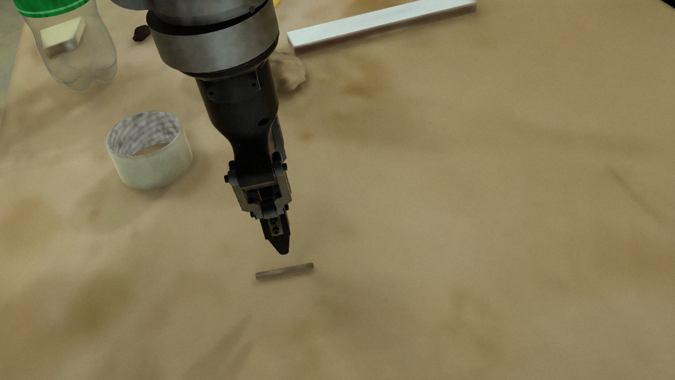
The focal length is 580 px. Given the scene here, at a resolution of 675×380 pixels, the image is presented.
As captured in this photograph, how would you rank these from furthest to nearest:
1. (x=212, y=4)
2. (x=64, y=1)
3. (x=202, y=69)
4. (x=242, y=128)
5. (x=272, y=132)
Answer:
(x=64, y=1)
(x=272, y=132)
(x=242, y=128)
(x=202, y=69)
(x=212, y=4)

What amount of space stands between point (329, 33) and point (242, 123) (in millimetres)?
456

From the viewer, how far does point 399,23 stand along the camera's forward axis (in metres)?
0.808

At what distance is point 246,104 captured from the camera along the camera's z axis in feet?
1.201

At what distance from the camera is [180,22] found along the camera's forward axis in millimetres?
316

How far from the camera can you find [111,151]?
0.596 meters

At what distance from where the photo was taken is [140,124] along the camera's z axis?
0.649 m

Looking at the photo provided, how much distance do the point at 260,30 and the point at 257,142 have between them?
8.0 cm

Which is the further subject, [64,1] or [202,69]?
[64,1]

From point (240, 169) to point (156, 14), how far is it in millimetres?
107

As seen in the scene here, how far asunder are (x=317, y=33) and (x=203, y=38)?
503mm

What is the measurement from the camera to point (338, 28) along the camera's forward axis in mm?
804

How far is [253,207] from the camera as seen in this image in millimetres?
411

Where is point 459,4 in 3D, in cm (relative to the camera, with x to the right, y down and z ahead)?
(17.4, -26.5, 82.5)

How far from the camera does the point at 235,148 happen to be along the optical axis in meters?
0.382

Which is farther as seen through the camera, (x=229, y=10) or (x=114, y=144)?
(x=114, y=144)

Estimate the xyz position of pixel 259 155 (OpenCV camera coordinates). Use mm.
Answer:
(-51, -23, 379)
